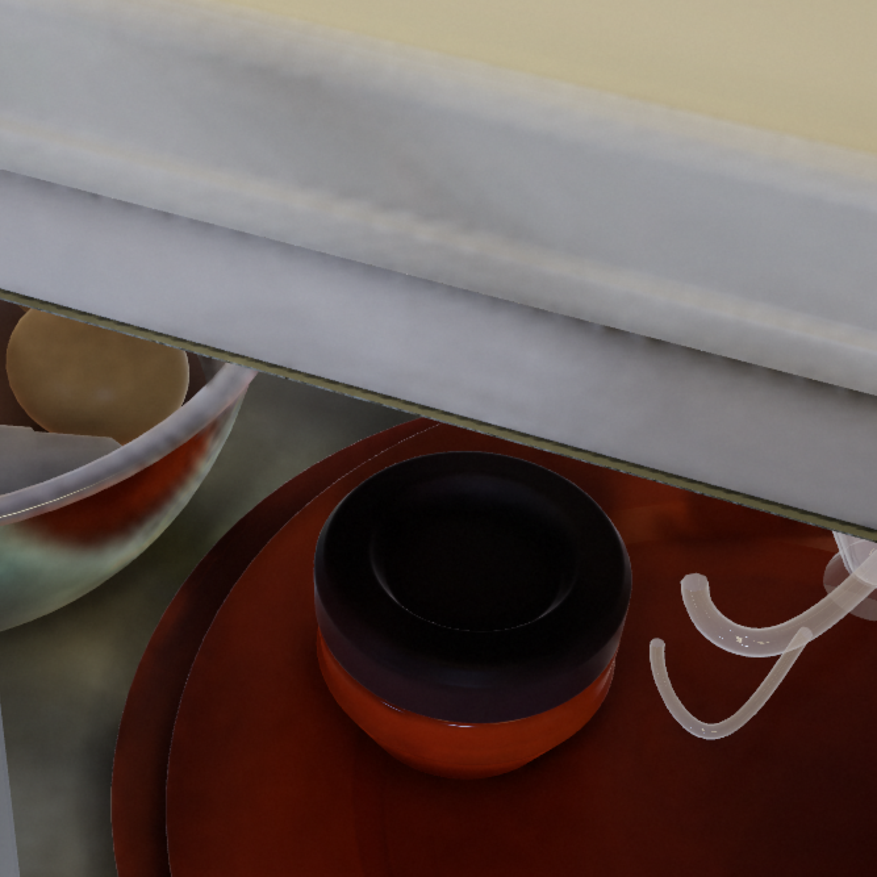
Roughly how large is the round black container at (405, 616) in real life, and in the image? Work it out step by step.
Physical size ≈ 6.5 cm
Edge pixels: (314, 587), (632, 587)
Size in pixels = 632 - 314 = 318 px
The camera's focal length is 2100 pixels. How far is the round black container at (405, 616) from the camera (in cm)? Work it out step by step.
Distance from the camera = focal length × physical size / size in pixels = 2100 × 6.5 / 318 = 42.9 cm
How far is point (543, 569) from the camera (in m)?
0.443
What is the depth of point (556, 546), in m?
0.446
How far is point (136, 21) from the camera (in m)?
0.172
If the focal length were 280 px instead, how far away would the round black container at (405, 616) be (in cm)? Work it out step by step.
Distance from the camera = focal length × physical size / size in pixels = 280 × 6.5 / 318 = 5.7 cm
